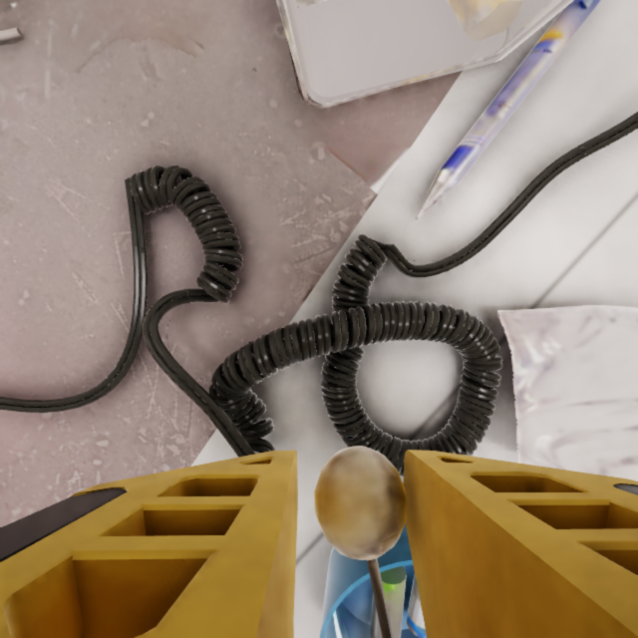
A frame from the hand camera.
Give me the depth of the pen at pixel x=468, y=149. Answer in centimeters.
Around 11.8 cm
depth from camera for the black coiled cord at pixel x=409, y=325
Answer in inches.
Around 4.5 in
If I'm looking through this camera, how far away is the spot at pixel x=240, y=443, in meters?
Around 0.106 m
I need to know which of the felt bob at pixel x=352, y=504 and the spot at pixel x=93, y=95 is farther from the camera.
The spot at pixel x=93, y=95
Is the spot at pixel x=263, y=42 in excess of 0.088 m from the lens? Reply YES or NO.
YES
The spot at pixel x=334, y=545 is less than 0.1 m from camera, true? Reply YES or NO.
YES
